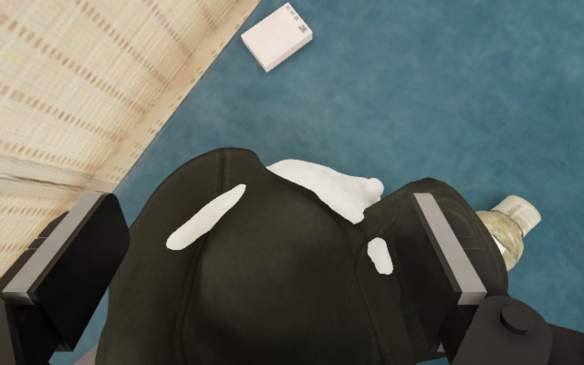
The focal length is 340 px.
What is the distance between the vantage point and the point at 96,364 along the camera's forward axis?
16.0 cm

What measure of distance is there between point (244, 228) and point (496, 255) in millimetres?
168

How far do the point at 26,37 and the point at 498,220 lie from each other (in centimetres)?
54.6

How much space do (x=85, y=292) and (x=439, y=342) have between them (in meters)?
0.087

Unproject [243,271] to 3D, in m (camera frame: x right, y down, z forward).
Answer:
(-0.014, 0.026, 0.101)

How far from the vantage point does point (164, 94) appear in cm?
65.4

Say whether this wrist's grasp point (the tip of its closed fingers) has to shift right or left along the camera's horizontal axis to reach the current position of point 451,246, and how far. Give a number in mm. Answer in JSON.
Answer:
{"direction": "right", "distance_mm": 47}

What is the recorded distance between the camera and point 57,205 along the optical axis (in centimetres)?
64.1

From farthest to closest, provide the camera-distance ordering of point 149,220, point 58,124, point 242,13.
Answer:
point 242,13
point 58,124
point 149,220

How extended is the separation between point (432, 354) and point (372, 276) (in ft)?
0.445

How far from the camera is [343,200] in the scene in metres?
0.163

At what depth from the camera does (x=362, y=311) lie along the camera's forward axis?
0.116 m

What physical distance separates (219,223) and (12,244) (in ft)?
2.073

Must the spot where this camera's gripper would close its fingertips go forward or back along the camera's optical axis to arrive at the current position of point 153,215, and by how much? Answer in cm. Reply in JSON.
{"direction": "forward", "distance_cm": 8.2}

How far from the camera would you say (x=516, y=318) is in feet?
0.204

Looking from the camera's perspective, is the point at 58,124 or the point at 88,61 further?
the point at 58,124

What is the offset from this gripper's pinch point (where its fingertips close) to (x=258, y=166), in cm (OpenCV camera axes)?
(-0.7, -1.5, 6.4)

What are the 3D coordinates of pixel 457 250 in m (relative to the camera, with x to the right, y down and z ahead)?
(0.038, 0.016, 0.079)

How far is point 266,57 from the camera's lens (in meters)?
0.426

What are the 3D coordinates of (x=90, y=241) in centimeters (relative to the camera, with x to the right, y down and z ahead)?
(-5.2, 1.5, 9.0)

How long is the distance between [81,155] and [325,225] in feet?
2.038

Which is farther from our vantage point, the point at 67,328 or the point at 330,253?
the point at 330,253

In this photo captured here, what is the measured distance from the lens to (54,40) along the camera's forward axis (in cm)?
41.2

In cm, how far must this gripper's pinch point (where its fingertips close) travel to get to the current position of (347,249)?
3.5

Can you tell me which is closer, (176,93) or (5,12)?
(5,12)

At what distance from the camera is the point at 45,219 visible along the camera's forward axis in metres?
0.629

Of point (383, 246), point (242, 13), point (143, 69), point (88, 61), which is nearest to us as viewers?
point (383, 246)
